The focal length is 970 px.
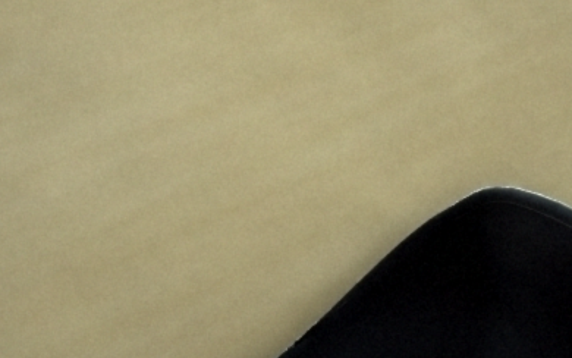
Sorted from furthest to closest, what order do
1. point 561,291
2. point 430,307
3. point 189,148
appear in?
point 189,148 > point 430,307 > point 561,291

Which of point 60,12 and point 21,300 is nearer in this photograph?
point 21,300

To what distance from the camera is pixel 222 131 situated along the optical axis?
30.8cm

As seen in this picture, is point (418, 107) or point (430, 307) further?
point (418, 107)

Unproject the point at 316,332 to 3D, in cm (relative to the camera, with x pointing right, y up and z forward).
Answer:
(0.8, -4.1, 26.3)

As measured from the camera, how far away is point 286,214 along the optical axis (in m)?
0.291

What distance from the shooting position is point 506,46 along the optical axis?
1.055 feet

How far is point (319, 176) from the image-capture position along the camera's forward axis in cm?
29.7

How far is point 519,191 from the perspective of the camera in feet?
0.776

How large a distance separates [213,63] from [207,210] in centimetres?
5.7

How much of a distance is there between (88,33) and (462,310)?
6.23 inches

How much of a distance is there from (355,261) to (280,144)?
4.7 cm

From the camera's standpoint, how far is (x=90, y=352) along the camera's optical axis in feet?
0.888

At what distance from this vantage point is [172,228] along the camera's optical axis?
29.0 centimetres

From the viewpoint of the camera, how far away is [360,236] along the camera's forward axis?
0.286 meters

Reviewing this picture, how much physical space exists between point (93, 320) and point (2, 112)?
3.24 inches

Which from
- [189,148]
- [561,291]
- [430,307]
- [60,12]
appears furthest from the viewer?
[60,12]

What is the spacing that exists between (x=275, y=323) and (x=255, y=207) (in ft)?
0.125

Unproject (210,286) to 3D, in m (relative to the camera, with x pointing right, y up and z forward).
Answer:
(-0.021, -0.031, 0.279)

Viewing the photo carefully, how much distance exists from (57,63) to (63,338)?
9.9 centimetres

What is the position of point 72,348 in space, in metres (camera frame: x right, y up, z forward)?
(-0.058, -0.046, 0.272)

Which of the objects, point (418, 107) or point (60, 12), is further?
point (60, 12)

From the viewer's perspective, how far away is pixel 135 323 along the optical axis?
275 mm
